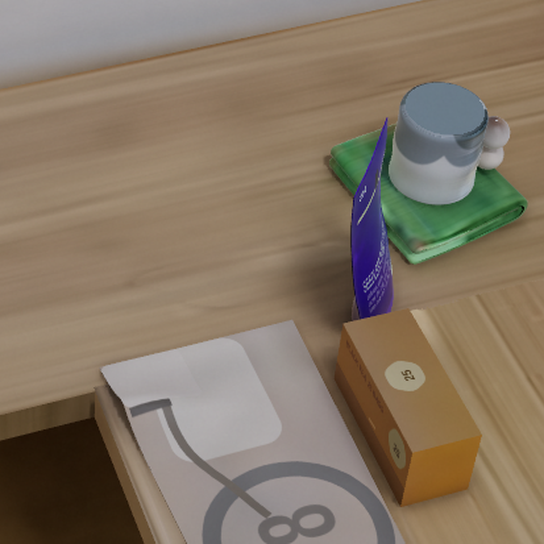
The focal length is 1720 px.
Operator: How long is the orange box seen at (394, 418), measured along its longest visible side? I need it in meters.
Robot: 0.17 meters
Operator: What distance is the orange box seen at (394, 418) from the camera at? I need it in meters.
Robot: 1.50 meters
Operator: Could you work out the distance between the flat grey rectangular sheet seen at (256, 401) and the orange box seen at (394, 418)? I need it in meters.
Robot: 0.16 meters
